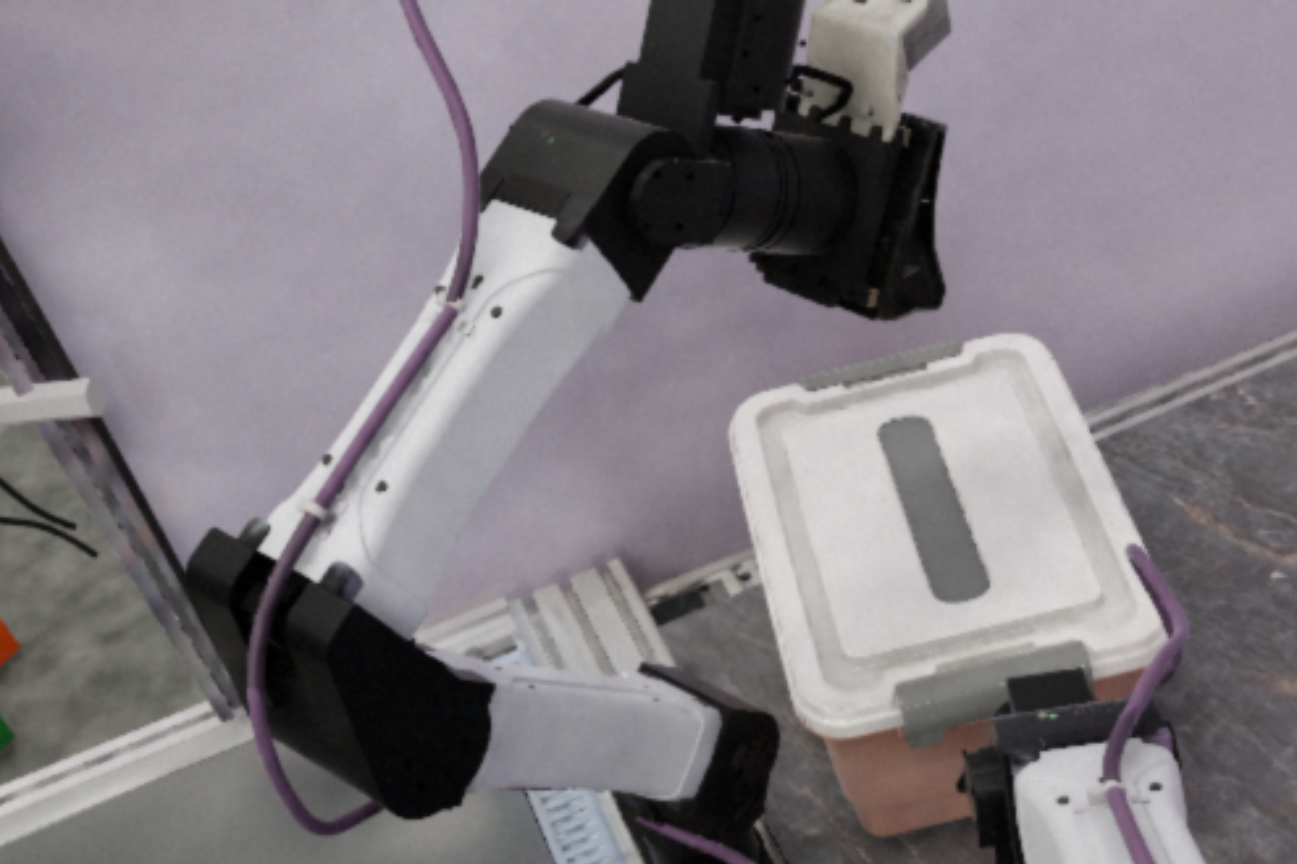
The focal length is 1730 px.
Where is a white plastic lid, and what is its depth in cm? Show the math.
Location: (941, 492)
Opposite edges: (761, 577), (1116, 488)
Apparent size = √((1116 − 761)² + (577 − 488)²) = 366 px
Real size ≈ 21.5 cm
Depth = focal length × real size ÷ apparent size = 1730 × 21.5 ÷ 366 = 101.6 cm
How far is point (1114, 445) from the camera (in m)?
1.270
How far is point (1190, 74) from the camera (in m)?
1.189
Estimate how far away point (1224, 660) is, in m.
1.116
